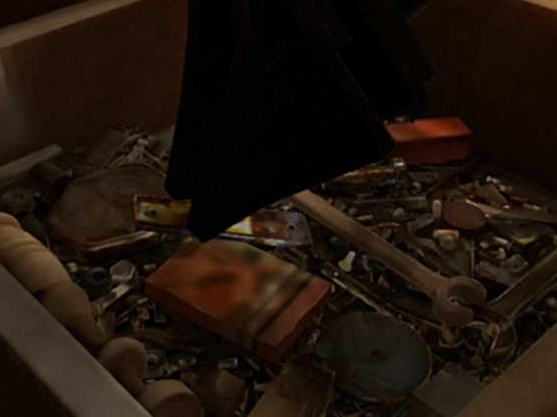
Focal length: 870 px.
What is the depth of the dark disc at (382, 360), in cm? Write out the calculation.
True size: about 4.5 cm
Edges: (313, 351), (431, 367)
Size in the image = sqrt((431 - 313)^2 + (367 - 351)^2) = 119 px
Distance = focal length * true size / size in the image = 870 * 4.5 / 119 = 32.9 cm
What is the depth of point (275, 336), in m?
0.332
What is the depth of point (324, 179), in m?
0.315
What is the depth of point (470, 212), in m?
0.428
